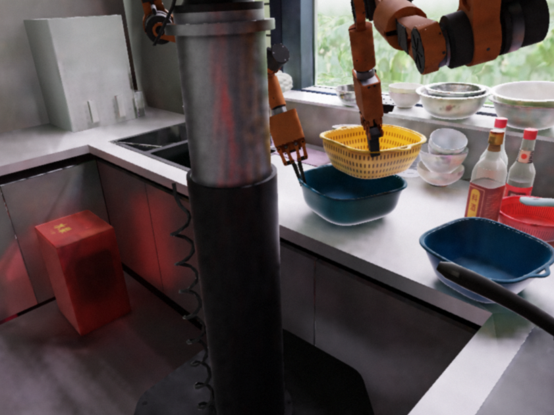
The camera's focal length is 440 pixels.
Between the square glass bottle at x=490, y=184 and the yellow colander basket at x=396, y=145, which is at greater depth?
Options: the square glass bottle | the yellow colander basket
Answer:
the yellow colander basket
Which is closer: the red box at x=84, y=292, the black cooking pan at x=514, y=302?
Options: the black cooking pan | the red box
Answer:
the black cooking pan
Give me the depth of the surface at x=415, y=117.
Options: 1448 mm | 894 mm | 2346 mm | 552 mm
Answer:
1448 mm
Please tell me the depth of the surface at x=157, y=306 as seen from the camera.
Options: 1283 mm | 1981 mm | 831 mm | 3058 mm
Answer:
1981 mm
